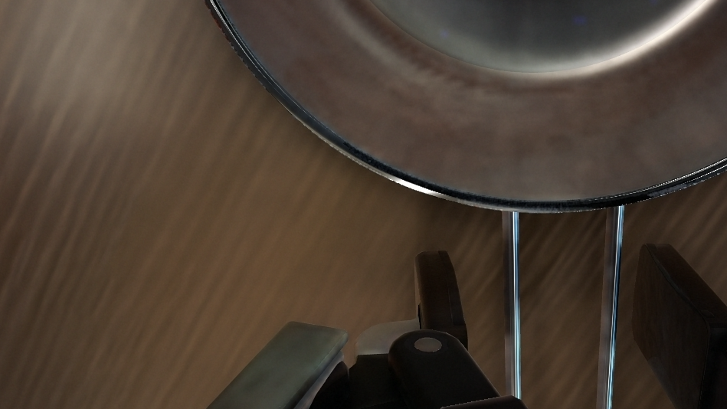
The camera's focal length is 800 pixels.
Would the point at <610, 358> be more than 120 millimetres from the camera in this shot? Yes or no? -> Yes.
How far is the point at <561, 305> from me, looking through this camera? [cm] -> About 18.4 centimetres.
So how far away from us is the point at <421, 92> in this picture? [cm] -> About 15.8 centimetres.
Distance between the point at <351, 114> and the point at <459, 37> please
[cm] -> About 3.1 centimetres.
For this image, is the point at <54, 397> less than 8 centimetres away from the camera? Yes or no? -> No.
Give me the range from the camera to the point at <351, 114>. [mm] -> About 149 millimetres.
